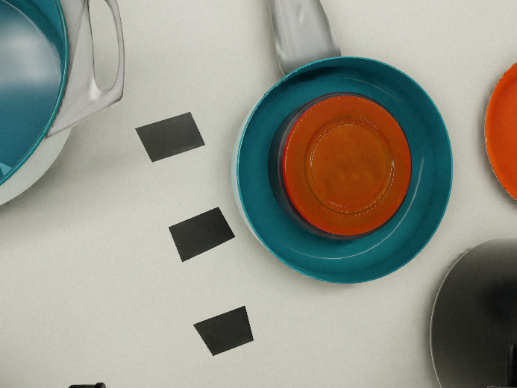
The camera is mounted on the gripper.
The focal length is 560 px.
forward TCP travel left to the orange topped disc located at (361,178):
15.2 cm
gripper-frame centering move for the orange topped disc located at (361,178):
right by 2.7 cm / down by 2.6 cm
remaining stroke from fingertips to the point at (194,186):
15.0 cm
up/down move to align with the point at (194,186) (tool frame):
down by 2.9 cm
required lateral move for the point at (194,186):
left
